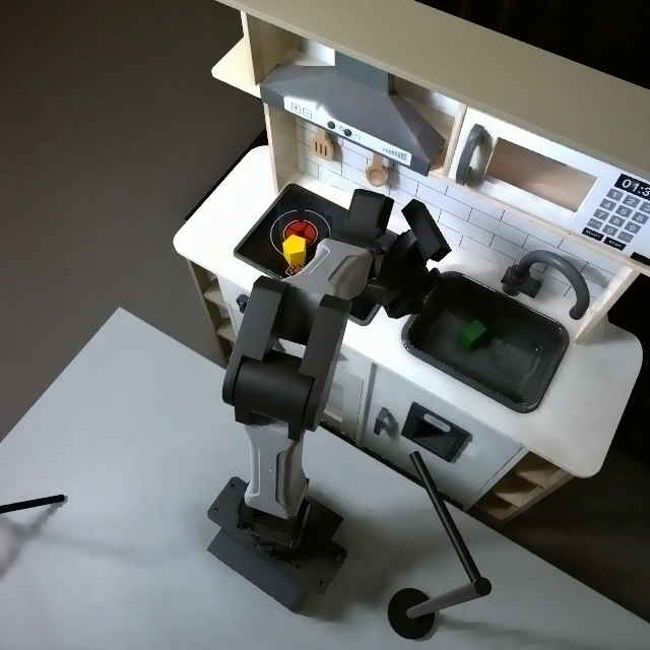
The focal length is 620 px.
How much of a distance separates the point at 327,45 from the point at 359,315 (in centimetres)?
42.7

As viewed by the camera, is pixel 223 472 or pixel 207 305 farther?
pixel 207 305

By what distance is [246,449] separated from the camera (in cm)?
104.6

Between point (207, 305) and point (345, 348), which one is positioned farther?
point (207, 305)

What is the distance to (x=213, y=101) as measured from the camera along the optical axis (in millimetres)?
2030

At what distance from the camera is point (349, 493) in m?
1.013

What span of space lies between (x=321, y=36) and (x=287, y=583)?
71.5 centimetres

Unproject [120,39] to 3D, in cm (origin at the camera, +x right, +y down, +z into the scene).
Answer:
(-71.9, -100.5, 217.1)

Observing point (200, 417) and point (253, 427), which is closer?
point (253, 427)

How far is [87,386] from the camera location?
1099mm

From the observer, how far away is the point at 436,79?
72.3 cm

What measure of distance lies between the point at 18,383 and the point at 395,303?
1.118 m

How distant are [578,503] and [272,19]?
1.221 metres

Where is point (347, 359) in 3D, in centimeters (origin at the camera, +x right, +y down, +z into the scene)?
(4.0, 6.0, 108.1)

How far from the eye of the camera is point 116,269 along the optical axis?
173.1 centimetres

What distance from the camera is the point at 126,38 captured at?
7.131ft

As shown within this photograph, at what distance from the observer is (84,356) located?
1.125 m

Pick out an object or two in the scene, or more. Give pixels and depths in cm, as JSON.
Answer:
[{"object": "wooden spoon", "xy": [377, 174], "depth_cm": 102.2}, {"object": "green block", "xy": [475, 327], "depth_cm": 104.5}, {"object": "yellow block", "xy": [299, 249], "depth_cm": 104.0}, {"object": "microwave", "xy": [570, 178], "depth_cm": 73.4}, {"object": "sink basin", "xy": [503, 369], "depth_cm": 105.1}, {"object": "tap spout", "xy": [576, 313], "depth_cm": 94.8}]
